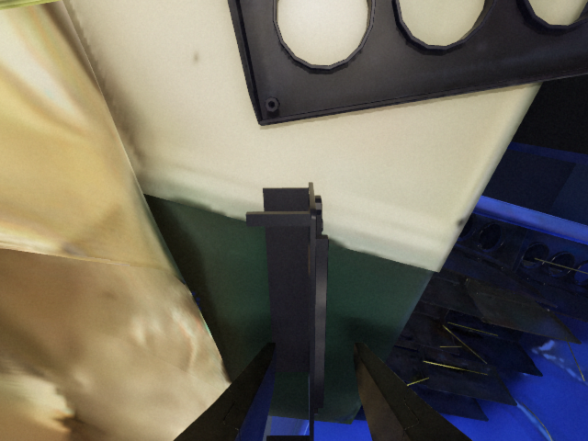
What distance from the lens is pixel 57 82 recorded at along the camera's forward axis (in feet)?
0.346

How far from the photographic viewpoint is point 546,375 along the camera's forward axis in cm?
47.8

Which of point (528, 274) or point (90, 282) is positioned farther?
point (528, 274)

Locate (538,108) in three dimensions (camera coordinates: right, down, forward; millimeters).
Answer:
(402, -183, 442)

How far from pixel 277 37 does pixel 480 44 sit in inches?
3.58

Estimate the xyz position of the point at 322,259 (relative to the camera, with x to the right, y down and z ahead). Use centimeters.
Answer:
(1.2, 1.6, 11.5)

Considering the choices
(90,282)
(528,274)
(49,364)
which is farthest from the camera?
(528,274)

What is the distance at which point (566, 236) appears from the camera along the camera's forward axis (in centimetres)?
22.7

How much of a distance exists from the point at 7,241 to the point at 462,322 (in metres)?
0.603

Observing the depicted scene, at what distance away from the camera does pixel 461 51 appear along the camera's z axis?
0.404 feet

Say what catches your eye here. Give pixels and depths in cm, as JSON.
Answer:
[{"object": "long dark casing", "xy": [306, 269], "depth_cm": 16.9}]

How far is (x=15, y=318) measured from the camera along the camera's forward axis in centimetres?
16.7

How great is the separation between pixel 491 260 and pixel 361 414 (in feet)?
1.304

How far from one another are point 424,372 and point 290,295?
444mm

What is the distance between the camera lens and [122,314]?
0.570ft

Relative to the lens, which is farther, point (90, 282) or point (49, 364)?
point (49, 364)

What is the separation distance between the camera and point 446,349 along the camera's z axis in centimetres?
43.1

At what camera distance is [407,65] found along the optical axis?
126 mm
